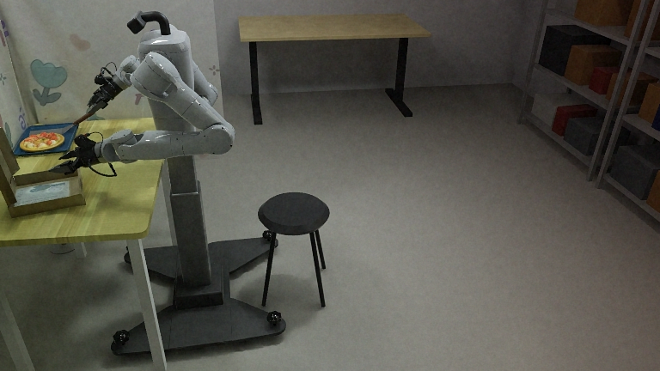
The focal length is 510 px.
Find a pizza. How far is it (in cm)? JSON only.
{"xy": [37, 146], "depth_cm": 213.4}
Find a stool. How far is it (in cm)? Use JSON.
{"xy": [280, 214], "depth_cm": 227.3}
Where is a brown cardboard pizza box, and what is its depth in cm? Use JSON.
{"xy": [76, 197], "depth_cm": 177.5}
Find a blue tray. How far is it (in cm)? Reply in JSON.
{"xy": [18, 150], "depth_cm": 213.3}
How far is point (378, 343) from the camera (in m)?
2.241
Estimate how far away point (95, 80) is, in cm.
213.5
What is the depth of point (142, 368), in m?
2.101
